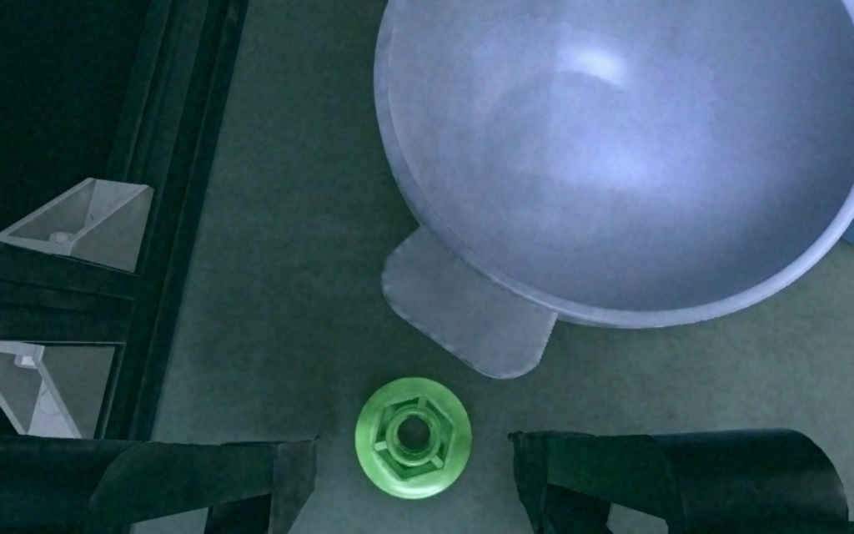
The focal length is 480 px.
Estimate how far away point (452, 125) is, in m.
0.16
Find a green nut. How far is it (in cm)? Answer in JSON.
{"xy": [435, 462], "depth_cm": 14.0}
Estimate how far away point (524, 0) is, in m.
0.16
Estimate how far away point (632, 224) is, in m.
0.16
